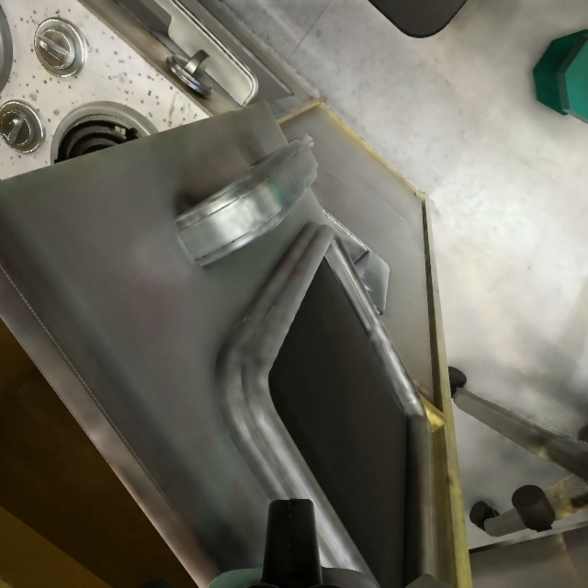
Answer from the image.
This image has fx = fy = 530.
Question: What left-right and up-down translation of the end effector aligns it with pixel <372, 554>, leaving depth alone?
(A) 3.1 cm left, 4.6 cm down (B) 3.1 cm right, 4.6 cm down (C) 3.1 cm right, 4.6 cm up (D) 3.1 cm left, 4.6 cm up
Answer: B

Question: What left-right and up-down translation of the end effector aligns it with pixel <437, 537>, leaving depth alone?
(A) 8.2 cm right, 9.4 cm up (B) 8.2 cm left, 9.4 cm up (C) 8.2 cm right, 9.4 cm down (D) 8.2 cm left, 9.4 cm down
Answer: C

Question: which way to nudge the arm for pixel <426, 463>, left or right
(A) left (B) right
Answer: B

Question: Along the approach direction, how far is pixel <372, 554> past the fingertips?
(A) 4.0 cm (B) 6.0 cm
Answer: B

